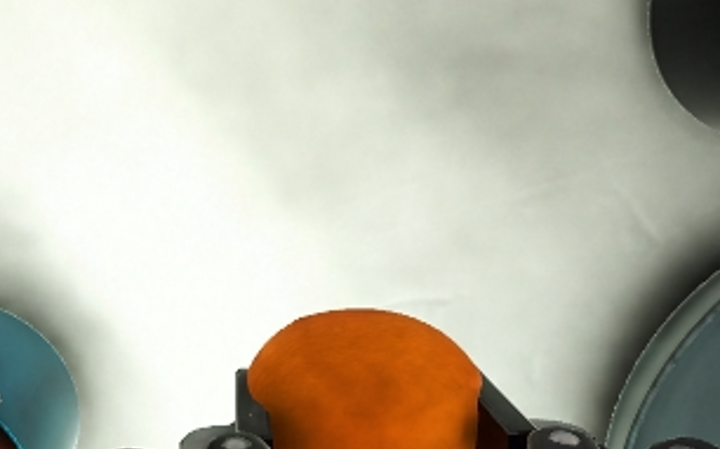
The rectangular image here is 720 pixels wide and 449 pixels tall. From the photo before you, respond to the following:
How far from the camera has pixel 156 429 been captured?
0.285 meters

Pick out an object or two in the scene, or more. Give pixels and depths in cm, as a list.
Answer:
- orange fruit (368, 379): 13.7 cm

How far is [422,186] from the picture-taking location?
28.9cm

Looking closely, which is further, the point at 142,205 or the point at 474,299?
the point at 474,299

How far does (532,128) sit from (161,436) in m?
0.213

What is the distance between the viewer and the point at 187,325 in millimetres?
278

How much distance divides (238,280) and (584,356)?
163mm

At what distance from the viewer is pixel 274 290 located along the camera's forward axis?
0.284 m

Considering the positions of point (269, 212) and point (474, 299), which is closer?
point (269, 212)

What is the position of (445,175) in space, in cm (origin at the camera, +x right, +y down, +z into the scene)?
(3.4, -2.0, 29.0)

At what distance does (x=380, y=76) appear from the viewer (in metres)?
0.276

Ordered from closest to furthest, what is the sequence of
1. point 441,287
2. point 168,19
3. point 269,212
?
point 168,19 → point 269,212 → point 441,287

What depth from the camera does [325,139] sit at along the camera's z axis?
10.88 inches

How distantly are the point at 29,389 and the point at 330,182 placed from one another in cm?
14.8

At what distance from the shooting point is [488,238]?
0.299 metres

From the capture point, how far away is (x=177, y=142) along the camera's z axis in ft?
0.863

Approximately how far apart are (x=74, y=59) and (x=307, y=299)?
14.2 cm

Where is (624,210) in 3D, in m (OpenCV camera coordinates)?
(0.109, -0.004, 0.310)
